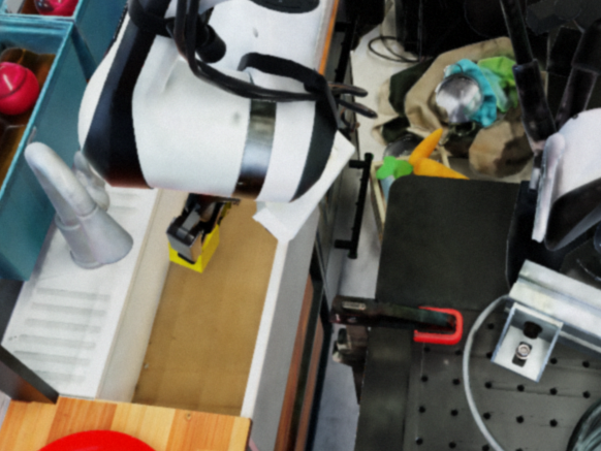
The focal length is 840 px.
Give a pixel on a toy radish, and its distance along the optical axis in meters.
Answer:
(10, 85), 0.860 meters

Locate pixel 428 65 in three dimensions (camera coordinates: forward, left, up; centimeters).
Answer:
(166.5, -25.6, 32.1)

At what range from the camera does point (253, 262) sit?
1007 millimetres

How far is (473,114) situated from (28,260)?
3.152 ft

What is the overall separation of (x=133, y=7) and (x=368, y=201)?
1116 mm

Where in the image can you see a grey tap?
[104, 227]

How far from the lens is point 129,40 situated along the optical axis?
51.9cm

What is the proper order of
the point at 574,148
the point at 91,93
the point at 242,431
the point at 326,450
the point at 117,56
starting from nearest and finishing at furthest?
the point at 117,56
the point at 91,93
the point at 574,148
the point at 242,431
the point at 326,450

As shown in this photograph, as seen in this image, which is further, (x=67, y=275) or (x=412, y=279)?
(x=67, y=275)

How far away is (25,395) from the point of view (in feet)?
2.77

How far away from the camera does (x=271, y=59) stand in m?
0.60

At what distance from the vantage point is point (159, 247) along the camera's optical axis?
3.275 feet

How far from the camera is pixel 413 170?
1440mm

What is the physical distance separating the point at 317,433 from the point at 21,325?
0.63m

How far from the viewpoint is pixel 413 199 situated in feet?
2.52

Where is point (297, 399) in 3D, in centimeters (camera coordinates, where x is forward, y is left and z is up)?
(120.1, 0.3, -24.9)

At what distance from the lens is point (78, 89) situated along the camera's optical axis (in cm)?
93.1

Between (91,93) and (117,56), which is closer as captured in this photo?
(117,56)

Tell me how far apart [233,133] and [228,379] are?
425 millimetres
